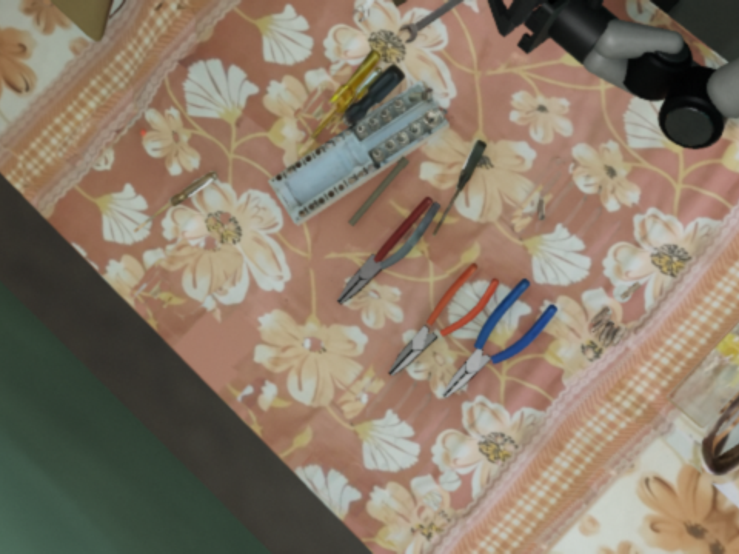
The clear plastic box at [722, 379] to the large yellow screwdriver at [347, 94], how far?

It comes to 52 cm.

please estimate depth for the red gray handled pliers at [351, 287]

The depth is 163 cm.

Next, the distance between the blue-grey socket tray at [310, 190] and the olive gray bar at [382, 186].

Approximately 8 cm.

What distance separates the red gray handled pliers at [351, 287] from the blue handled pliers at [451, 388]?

roughly 16 cm

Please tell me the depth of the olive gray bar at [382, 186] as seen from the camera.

It's about 164 cm away.

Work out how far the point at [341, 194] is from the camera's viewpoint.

That's 163 cm.

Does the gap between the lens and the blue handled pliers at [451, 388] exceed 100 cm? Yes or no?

Yes.

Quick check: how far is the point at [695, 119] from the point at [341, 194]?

Somewhere around 42 cm.

